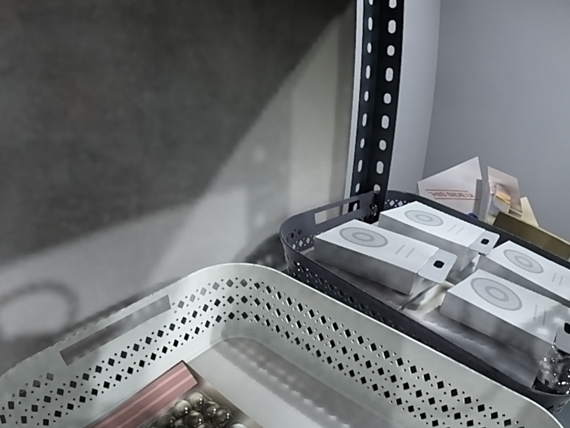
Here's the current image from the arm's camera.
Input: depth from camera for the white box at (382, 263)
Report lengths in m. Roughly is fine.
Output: 0.33 m.
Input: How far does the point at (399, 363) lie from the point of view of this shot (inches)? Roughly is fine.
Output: 11 in.
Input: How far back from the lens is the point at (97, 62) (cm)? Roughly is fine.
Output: 23 cm.
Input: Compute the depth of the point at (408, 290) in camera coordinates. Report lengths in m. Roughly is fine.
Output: 0.32 m.
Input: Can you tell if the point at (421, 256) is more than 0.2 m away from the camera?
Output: Yes.
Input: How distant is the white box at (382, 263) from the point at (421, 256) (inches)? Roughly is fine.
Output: 2 in.
